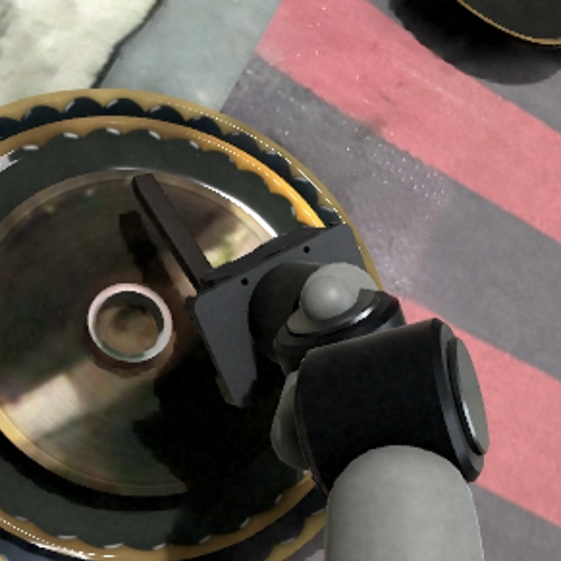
The real width of the small ring at (160, 309) is roughly 54mm.
